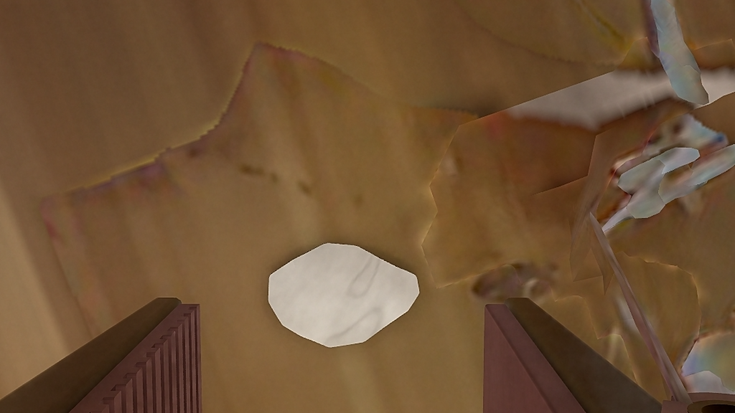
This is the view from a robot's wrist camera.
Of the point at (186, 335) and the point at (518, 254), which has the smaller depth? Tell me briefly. The point at (186, 335), I think.
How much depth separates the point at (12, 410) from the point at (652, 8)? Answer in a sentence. It's 10.5 cm deeper.
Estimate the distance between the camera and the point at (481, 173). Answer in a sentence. It's about 17.7 cm away.
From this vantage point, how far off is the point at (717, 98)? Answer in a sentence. It's 18.6 cm away.
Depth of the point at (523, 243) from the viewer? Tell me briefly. Approximately 17.9 cm.
